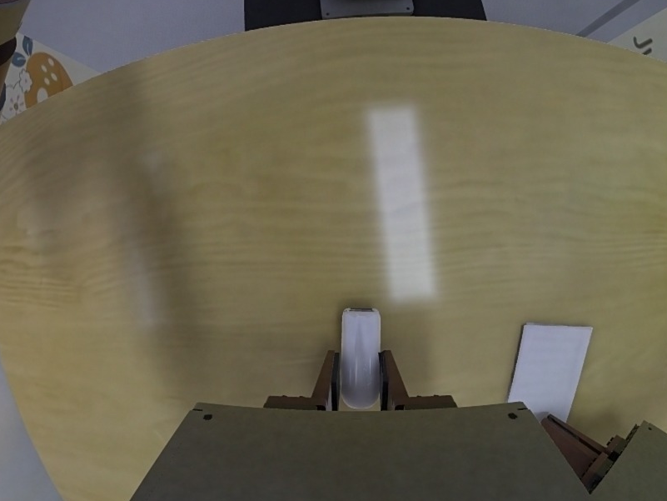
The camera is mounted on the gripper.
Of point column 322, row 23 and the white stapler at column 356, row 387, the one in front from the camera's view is the white stapler at column 356, row 387.
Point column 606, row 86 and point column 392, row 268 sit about 0.249 m from each other.
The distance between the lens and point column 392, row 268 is 0.243 m.
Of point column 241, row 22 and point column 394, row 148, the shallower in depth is point column 394, row 148.
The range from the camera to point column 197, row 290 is 0.252 m.
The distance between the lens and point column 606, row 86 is 0.217 m.
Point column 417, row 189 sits 0.236 m from the camera.
